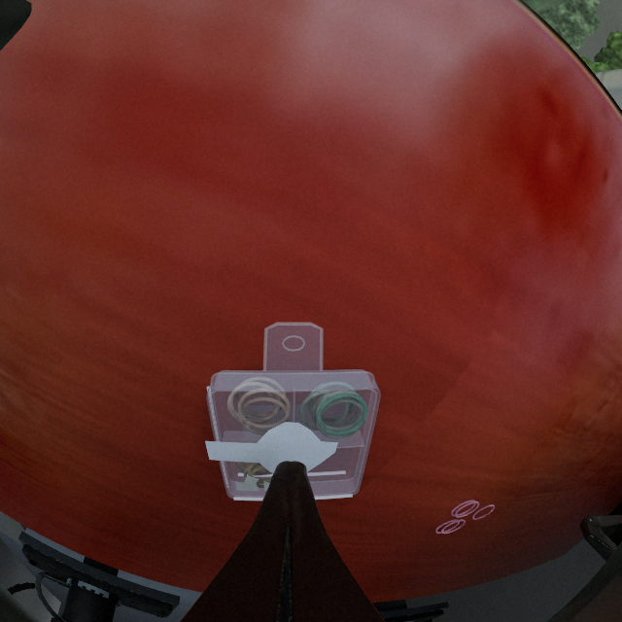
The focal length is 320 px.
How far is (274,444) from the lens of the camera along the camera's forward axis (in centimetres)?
11.8

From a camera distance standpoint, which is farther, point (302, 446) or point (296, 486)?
point (302, 446)

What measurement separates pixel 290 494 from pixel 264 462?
0.172 feet

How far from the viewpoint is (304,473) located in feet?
0.274

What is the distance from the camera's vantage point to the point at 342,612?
3.6cm

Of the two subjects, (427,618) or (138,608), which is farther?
(427,618)

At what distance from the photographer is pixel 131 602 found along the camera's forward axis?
22.5cm

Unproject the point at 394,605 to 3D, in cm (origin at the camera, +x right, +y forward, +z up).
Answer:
(13.9, 35.9, -49.5)

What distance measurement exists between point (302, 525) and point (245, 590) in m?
0.023

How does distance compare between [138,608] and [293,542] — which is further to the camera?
[138,608]

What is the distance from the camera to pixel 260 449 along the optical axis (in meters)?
0.118

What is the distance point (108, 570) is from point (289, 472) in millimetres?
400

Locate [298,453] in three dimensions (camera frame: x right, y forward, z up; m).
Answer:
(-0.005, 0.121, -0.058)

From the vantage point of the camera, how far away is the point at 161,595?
24.1 cm

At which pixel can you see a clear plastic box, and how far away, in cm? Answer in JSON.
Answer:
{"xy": [310, 434], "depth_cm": 11.7}

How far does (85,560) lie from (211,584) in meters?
0.414

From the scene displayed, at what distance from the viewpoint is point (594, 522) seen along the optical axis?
3.68 inches

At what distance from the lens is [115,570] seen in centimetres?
24.7
